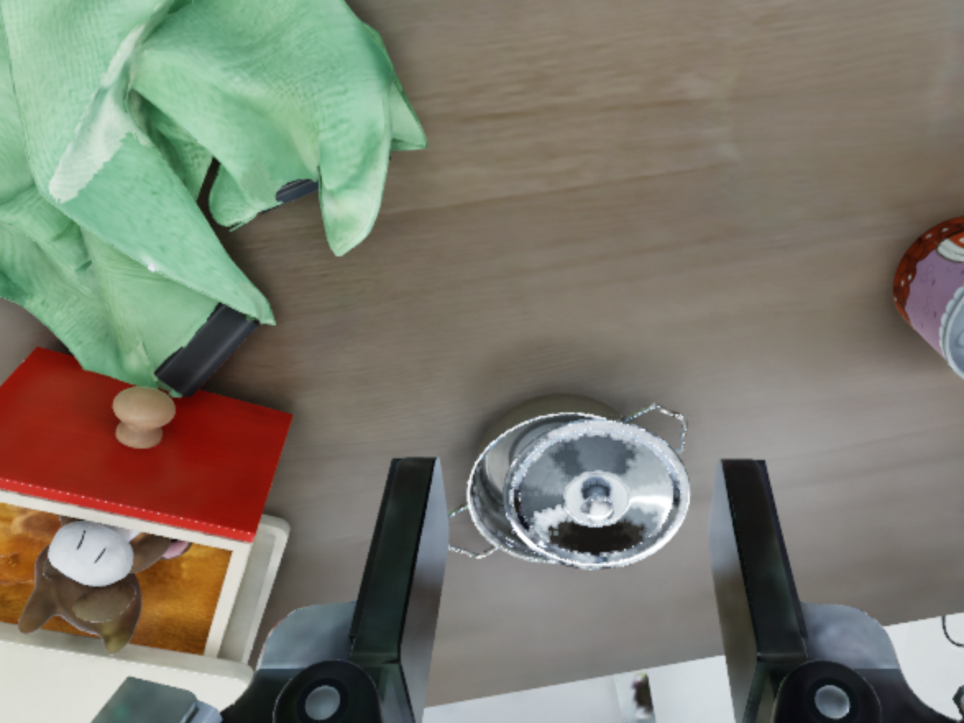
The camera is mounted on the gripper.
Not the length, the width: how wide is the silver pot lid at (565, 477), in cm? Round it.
10 cm
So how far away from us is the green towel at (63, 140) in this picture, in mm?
277 mm
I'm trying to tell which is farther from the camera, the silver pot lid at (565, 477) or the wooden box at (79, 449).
The silver pot lid
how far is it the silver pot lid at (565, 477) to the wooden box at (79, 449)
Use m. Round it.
0.22 m
